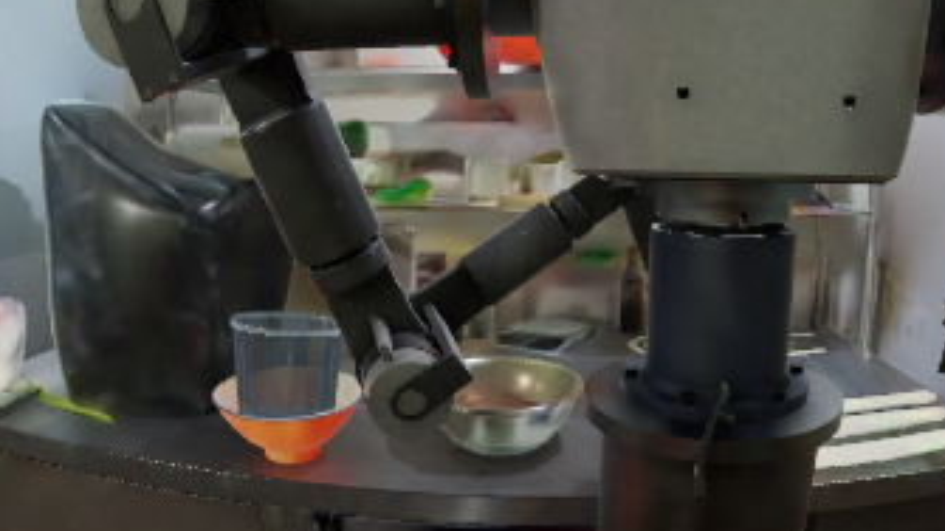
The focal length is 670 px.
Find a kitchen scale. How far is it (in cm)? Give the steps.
Position in the image: (526, 334)
Endpoints: (496, 336), (589, 336)
Apparent size = 589 − 496 = 93 px
Physical size ≈ 20.3 cm
Distance from the camera = focal length × physical size / apparent size = 670 × 20.3 / 93 = 146.2 cm
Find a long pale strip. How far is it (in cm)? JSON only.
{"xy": [909, 447], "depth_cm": 79.6}
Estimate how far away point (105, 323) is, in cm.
84.8
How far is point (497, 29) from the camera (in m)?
0.42
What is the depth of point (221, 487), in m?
0.75
